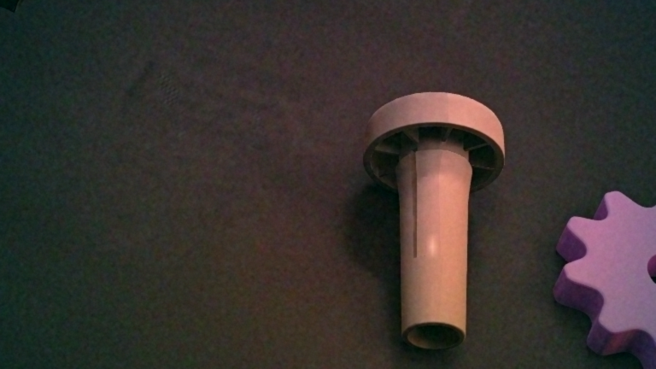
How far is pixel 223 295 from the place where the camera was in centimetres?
37.3

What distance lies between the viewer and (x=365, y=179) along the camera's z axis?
408mm

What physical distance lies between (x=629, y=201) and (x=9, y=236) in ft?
0.489

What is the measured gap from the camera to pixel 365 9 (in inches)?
17.84

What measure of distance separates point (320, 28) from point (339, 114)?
32 millimetres

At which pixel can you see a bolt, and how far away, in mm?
(467, 155), 392 mm

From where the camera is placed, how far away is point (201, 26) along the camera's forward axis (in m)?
0.434

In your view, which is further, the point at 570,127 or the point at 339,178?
the point at 570,127

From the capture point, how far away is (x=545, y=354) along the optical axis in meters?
0.382

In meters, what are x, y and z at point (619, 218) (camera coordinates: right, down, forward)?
(0.070, 0.008, 0.404)

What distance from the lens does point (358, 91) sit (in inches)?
16.92

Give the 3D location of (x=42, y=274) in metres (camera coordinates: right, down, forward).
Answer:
(-0.063, 0.020, 0.366)

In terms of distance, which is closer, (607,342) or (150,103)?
(607,342)

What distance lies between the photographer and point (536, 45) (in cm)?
45.9

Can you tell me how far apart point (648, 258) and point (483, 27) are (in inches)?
3.66

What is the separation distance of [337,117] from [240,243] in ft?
0.173

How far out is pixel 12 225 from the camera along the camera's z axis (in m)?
0.374
